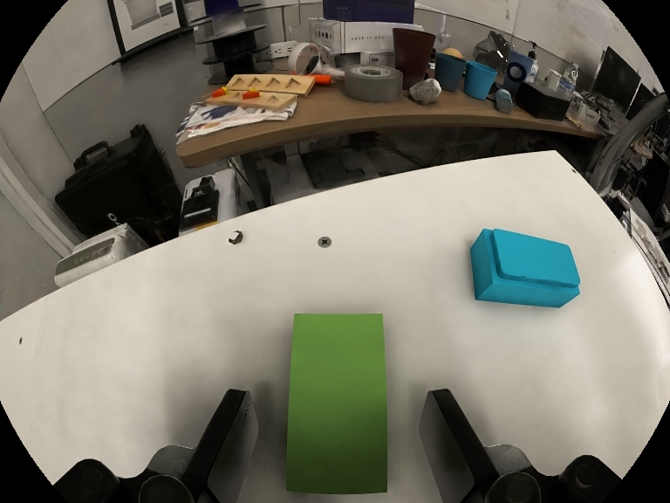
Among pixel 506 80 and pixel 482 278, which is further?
pixel 506 80

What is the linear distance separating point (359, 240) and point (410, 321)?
0.051 metres

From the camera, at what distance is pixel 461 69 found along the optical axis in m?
0.411

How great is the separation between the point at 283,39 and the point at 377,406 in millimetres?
1018

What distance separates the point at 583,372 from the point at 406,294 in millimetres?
124

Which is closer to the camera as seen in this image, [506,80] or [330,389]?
[330,389]

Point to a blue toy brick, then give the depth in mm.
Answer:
(550, 279), 91 mm

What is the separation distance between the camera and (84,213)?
26.35 inches

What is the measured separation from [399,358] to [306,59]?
0.828 meters

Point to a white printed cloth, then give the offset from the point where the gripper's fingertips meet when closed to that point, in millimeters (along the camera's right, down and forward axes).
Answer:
(207,119), offset (-242, -301, 313)

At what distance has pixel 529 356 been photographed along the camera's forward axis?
9.4 cm

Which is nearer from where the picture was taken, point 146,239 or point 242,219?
point 242,219

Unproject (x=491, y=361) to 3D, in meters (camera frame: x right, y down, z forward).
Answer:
(0.074, 0.052, 0.096)

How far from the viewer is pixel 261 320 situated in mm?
112

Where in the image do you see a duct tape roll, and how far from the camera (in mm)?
(356, 86), 392 mm

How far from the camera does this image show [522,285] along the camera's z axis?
9.6 centimetres

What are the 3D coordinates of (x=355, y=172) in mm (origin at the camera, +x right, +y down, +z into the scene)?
(75, -290, 894)

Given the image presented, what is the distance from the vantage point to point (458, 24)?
2.214 feet

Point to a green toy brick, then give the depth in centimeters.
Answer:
[343, 416], 6.8 centimeters

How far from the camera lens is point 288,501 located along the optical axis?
65 millimetres

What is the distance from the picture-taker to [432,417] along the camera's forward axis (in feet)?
0.203
